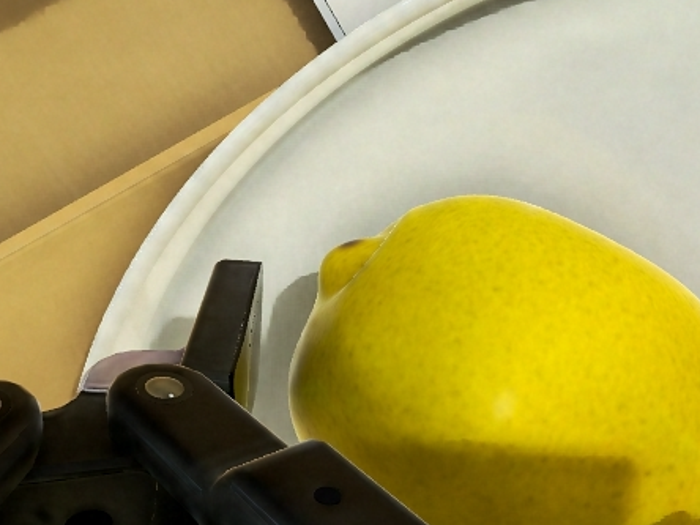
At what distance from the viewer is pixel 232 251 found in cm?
18.7

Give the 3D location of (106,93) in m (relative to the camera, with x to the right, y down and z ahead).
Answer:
(-0.053, -0.037, 0.219)

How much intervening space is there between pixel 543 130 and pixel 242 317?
0.069 meters

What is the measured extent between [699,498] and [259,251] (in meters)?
0.088

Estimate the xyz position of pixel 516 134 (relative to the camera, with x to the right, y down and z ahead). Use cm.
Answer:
(2.9, -2.2, 17.4)

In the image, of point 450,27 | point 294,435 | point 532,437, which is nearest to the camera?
point 532,437

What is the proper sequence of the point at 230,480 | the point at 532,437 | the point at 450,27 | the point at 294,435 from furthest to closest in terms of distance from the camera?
the point at 294,435 → the point at 450,27 → the point at 532,437 → the point at 230,480

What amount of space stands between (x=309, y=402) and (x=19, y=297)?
0.083m

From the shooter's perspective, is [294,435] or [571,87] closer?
[571,87]

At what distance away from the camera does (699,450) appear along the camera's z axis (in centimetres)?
13.7

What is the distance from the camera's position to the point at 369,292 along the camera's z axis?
0.143 meters

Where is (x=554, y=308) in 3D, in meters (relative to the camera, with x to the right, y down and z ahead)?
(0.027, 0.006, 0.134)

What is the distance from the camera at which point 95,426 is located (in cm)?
11.3

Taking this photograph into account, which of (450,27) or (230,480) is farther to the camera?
(450,27)

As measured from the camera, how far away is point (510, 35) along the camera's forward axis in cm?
16.8

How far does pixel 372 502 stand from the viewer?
88mm

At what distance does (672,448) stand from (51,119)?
0.151 meters

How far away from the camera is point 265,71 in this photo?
215 mm

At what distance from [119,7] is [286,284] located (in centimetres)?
7.2

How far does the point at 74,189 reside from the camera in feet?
0.750

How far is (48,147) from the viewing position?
225mm

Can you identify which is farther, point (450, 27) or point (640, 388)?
point (450, 27)

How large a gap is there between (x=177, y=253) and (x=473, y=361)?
72 millimetres
